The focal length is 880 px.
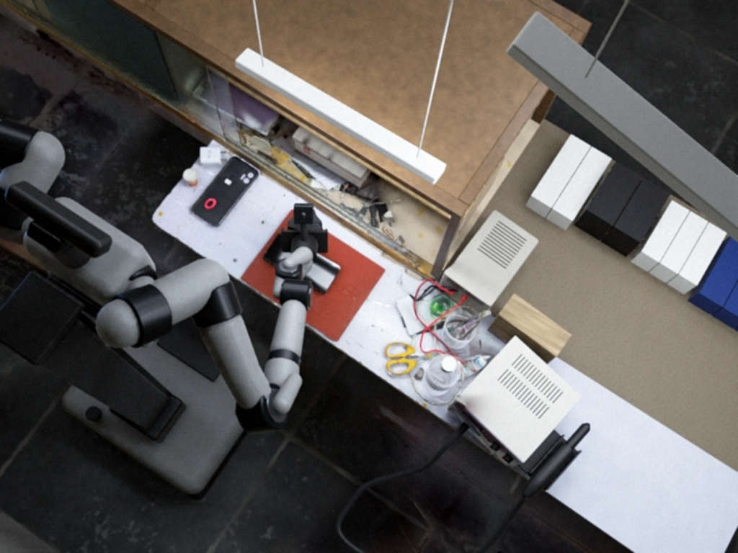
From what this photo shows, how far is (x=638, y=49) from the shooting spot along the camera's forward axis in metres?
3.076

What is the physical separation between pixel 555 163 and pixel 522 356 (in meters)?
0.501

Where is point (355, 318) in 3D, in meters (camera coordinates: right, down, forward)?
(-0.030, 0.096, 2.010)

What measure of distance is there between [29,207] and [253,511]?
1485 millimetres

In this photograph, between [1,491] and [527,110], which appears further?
[1,491]

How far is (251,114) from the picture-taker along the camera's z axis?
6.768 feet

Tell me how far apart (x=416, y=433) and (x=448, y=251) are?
96.9 cm

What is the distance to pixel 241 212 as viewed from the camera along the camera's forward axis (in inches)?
81.59

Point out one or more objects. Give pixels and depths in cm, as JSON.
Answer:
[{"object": "power supply", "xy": [501, 250], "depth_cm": 192.2}, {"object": "red mat", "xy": [359, 276], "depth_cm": 203.7}, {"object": "black phone case", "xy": [225, 196], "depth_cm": 208.0}, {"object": "soldering station", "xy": [517, 400], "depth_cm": 181.7}]

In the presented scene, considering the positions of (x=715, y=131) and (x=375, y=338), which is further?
(x=715, y=131)

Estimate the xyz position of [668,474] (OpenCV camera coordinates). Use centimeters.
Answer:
(65.8, 43.5, 193.7)

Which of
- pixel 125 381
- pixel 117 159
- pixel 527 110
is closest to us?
pixel 527 110

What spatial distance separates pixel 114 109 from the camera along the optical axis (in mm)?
2932

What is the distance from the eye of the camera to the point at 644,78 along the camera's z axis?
119.86 inches

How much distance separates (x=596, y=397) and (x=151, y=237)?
59.56 inches

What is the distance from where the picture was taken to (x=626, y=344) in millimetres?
2018

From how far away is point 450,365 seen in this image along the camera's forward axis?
69.58 inches

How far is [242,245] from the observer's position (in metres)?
2.050
